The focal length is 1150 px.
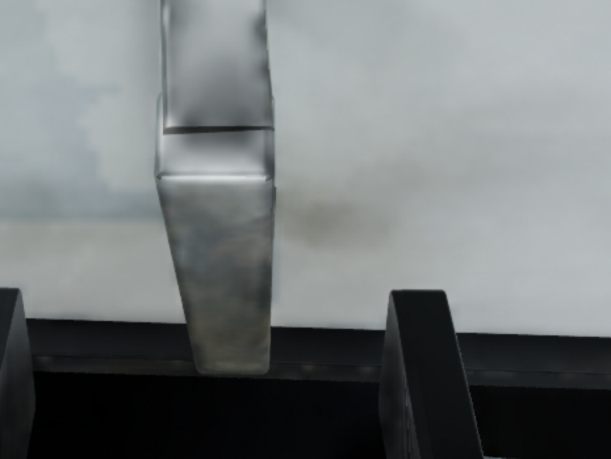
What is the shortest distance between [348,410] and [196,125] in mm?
520

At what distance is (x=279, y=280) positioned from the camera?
24.7 centimetres

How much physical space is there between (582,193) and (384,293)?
0.06 m

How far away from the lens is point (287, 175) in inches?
7.71

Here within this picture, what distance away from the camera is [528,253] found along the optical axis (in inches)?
9.17

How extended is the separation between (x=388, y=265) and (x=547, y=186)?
0.154ft

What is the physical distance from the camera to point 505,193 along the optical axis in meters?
0.20

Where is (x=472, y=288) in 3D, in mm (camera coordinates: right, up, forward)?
(36, -13, 254)

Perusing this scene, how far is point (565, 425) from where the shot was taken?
49.1 cm

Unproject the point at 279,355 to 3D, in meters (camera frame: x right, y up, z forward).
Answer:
(-0.006, -0.030, 0.278)

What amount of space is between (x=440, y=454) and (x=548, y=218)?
0.10 m

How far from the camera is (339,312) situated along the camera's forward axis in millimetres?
269

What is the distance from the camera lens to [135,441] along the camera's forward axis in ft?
1.99

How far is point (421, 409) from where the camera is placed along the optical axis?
13.1 centimetres

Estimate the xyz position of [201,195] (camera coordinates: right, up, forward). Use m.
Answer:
(-0.011, 0.004, 0.120)

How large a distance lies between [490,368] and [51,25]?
0.549 feet

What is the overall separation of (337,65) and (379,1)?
0.055ft

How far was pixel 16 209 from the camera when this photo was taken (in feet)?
0.69
